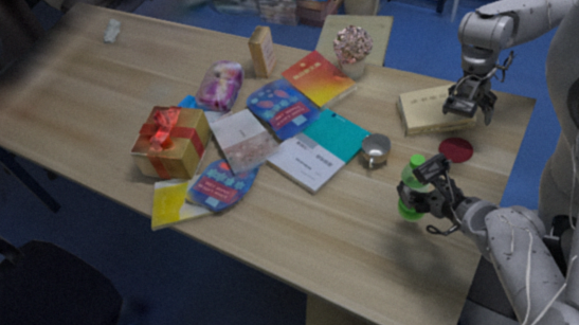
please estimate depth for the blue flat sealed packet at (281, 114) 1.51 metres
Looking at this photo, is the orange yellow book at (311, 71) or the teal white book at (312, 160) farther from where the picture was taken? The orange yellow book
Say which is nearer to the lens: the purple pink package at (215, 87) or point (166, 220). Point (166, 220)
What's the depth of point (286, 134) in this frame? 1.46 metres
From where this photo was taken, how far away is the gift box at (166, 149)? 1.36 metres
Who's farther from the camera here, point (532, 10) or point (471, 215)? Point (532, 10)
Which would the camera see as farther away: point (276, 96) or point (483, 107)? Point (276, 96)
